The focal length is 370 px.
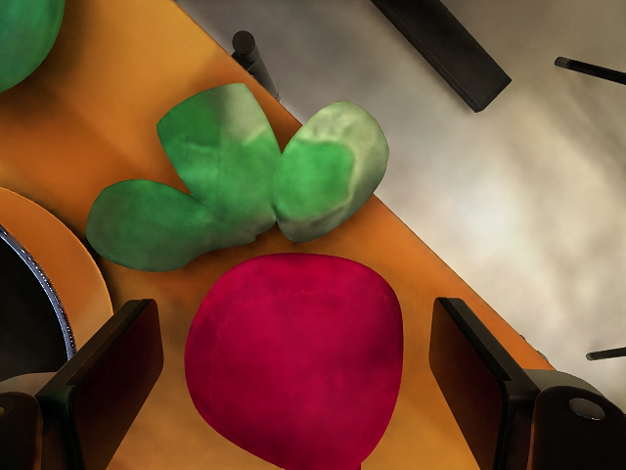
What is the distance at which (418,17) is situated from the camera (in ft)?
1.99

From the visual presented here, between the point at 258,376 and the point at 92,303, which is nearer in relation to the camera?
the point at 258,376

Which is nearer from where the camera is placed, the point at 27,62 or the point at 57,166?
the point at 27,62

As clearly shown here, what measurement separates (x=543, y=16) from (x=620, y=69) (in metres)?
0.17

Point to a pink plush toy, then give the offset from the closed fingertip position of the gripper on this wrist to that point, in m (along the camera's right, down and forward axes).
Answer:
(287, 326), offset (-0.002, -0.002, -0.016)

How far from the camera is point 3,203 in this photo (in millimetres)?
106

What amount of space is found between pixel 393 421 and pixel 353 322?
67 mm

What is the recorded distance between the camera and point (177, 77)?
118 millimetres

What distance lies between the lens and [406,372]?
0.14 meters

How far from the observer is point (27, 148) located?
4.78 inches

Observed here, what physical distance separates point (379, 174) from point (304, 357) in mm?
56

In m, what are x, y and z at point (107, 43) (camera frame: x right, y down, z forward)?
(-0.064, -0.059, 0.116)

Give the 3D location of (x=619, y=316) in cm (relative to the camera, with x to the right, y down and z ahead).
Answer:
(60.9, 16.2, 74.3)

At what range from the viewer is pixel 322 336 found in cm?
9.3

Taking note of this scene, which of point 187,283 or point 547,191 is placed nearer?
point 187,283

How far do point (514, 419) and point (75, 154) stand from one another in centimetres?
13.8

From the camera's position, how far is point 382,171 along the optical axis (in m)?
0.11

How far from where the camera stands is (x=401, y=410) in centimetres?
13.9
